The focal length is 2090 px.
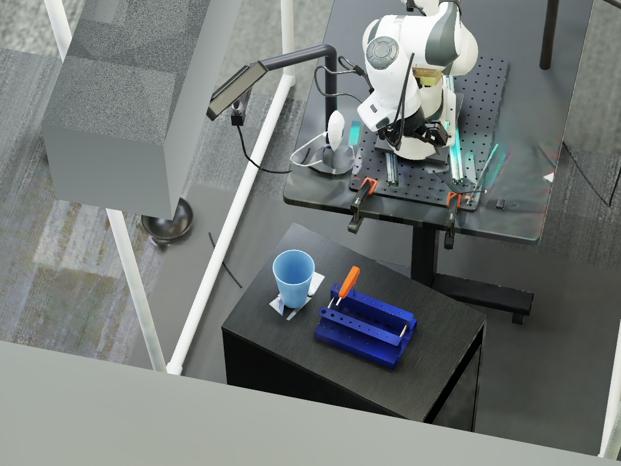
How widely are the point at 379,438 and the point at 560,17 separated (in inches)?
110.17

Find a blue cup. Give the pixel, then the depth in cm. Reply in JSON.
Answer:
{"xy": [294, 267], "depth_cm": 459.4}

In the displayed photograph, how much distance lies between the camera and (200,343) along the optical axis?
18.641 ft

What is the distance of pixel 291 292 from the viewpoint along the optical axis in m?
4.541

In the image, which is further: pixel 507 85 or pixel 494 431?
pixel 494 431

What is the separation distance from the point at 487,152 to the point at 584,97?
1253mm

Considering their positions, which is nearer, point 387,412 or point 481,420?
point 387,412

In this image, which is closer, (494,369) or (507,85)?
(507,85)

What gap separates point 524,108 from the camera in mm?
5029

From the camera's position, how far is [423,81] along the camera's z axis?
14.171 feet

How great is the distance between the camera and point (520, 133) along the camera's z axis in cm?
499.0

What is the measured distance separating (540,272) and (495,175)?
0.925 meters

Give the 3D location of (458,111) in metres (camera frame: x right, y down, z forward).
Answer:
(0.350, -0.288, 4.961)

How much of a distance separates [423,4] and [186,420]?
212.2cm

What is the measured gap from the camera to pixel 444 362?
178.91 inches

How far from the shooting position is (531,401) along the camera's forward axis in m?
5.571

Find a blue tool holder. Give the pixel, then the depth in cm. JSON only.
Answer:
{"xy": [383, 337], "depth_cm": 448.8}

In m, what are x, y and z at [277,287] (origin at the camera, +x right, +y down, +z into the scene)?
(-0.074, 0.122, 4.654)

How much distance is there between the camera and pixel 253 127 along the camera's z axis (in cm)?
607.6
